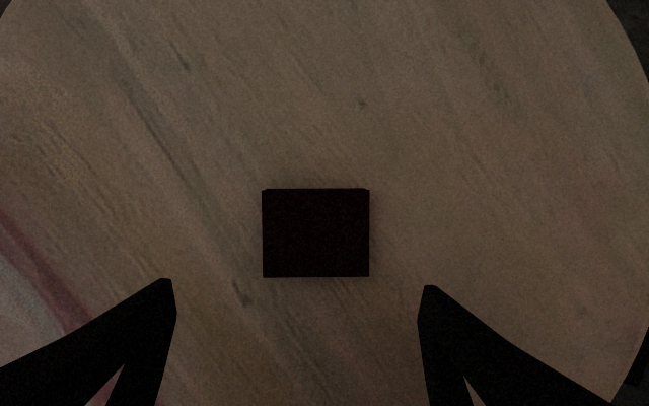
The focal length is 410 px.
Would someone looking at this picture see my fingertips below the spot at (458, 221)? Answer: Yes
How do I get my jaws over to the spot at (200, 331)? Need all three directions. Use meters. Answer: Left 0.047 m, down 0.059 m and forward 0.043 m
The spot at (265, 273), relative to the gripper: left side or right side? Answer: Left
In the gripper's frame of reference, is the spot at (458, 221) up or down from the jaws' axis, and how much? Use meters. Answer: Down 0.016 m
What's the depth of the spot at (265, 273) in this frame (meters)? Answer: 0.168 m
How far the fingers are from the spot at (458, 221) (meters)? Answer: 0.094 m
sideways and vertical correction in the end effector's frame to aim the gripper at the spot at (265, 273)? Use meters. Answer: Left 0.017 m and down 0.029 m
